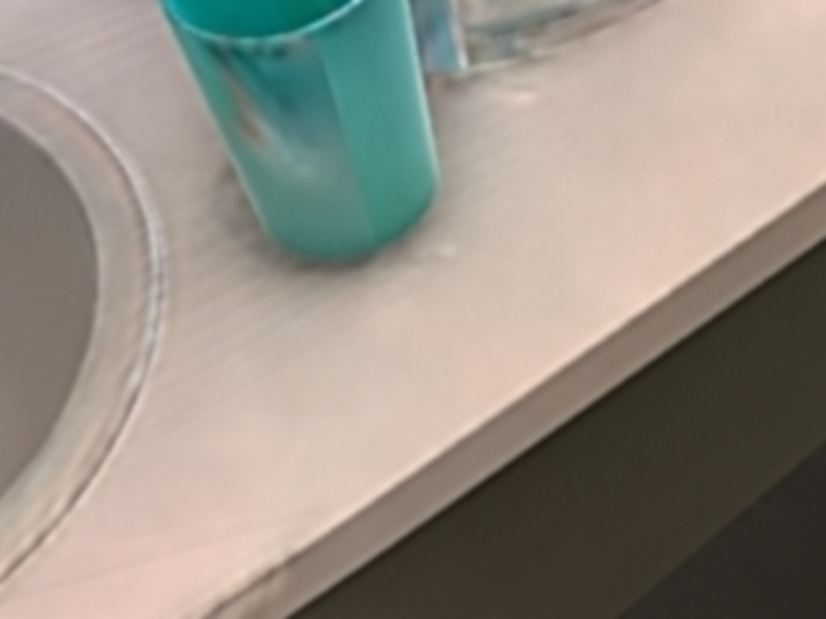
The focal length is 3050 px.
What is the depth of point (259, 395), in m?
0.508
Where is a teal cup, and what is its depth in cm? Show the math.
Position in the image: (345, 129)
Endpoints: (200, 89), (415, 50)
Span in the image = √((415 - 200)² + (89 - 50)²) = 219 px
Physical span ≈ 3.6 cm
Depth = focal length · physical span / span in the image = 3050 · 3.6 / 219 = 50.1 cm
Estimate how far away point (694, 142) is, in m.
0.529
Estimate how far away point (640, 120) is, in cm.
53.6
